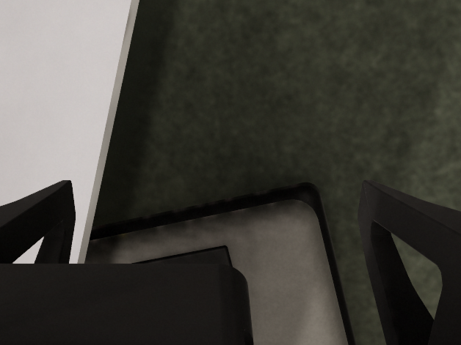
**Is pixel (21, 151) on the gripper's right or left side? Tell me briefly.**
Going by the photo, left.

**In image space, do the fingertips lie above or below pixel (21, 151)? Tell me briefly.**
The fingertips appear below pixel (21, 151) in the frame.

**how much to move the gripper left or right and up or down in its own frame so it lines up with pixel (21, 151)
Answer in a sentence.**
It's 157 mm left and 146 mm down in the gripper's frame.

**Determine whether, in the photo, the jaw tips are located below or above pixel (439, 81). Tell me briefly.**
The jaw tips appear below pixel (439, 81) in the photo.

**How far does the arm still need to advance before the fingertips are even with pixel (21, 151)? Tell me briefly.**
About 299 mm.

